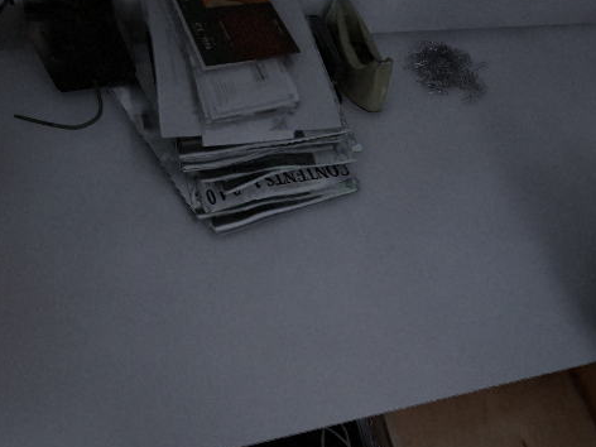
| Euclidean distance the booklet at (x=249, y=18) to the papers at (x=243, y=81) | 4.5 in. |
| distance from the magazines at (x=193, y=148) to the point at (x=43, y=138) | 9.2 in. |
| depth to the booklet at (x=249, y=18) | 21.7 in. |
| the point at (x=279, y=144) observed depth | 19.4 in. |
